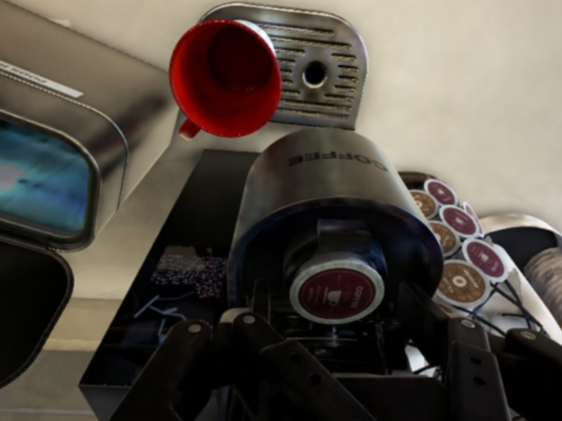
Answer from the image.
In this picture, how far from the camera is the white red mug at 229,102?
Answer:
Looks like 327 millimeters.
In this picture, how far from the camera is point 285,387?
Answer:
Looks like 81 millimeters.
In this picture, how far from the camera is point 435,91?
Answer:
Looks like 398 millimeters.
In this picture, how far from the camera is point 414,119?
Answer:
Looks like 419 millimeters.
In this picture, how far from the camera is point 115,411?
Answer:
Looks like 73 millimeters.
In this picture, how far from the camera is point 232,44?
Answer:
Looks like 326 millimeters.
